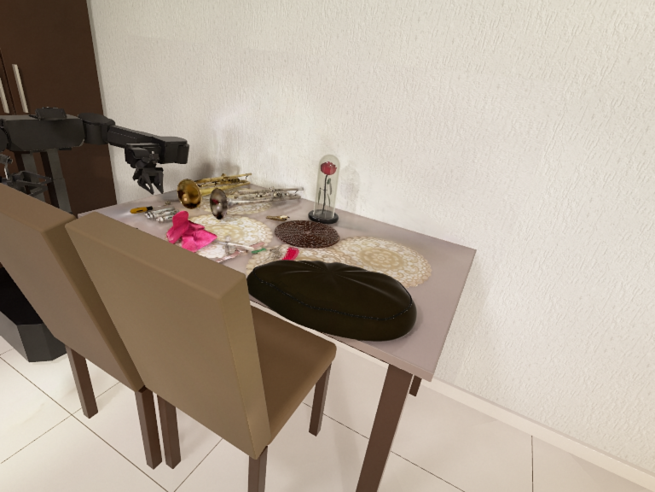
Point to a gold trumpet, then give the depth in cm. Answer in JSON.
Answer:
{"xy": [194, 192], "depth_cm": 145.8}

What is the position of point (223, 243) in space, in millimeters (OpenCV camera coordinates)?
(-349, -10, 1176)

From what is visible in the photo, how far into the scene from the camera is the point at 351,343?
0.85 metres

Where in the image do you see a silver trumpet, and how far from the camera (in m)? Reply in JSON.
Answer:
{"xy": [220, 202], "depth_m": 1.385}

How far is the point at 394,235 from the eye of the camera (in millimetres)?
1439

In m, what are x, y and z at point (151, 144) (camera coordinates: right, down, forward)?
(-0.748, -0.429, 1.485)

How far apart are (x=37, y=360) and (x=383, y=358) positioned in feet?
5.32

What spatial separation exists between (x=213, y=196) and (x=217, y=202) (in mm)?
26

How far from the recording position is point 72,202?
2132 millimetres

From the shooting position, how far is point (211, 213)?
1419 mm

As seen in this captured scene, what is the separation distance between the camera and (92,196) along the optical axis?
2.23m

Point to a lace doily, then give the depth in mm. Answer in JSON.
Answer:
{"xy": [385, 260], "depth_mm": 1223}

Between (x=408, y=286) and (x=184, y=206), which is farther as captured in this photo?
(x=184, y=206)

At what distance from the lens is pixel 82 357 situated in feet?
4.17

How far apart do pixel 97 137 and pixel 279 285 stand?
1.29 meters

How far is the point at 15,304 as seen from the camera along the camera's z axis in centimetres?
157.3

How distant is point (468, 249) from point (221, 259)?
947 millimetres

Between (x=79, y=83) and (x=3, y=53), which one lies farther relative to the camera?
(x=79, y=83)

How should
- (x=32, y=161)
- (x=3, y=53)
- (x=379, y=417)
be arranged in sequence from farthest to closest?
(x=3, y=53), (x=32, y=161), (x=379, y=417)

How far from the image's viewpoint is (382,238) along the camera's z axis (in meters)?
1.39
